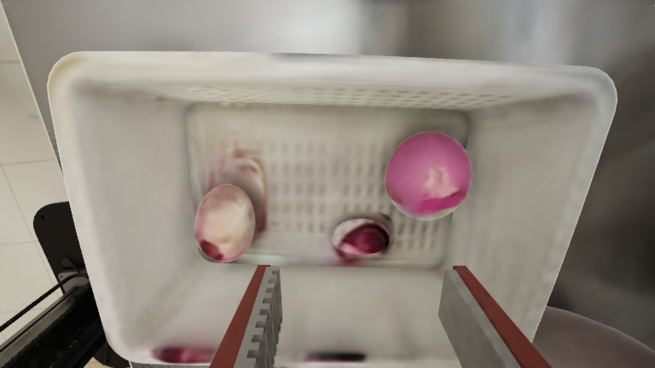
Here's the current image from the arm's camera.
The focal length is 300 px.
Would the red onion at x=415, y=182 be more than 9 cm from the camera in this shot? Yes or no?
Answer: Yes.
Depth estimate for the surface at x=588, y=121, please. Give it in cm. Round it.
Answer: Approximately 12 cm.
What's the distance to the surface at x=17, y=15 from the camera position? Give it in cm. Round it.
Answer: Approximately 17 cm.
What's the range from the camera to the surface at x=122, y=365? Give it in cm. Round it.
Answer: Approximately 94 cm.
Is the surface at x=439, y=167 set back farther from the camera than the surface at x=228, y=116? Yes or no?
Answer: No.
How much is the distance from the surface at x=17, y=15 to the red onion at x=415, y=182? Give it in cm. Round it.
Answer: Approximately 24 cm.
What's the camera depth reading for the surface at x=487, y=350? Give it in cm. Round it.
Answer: Approximately 7 cm.
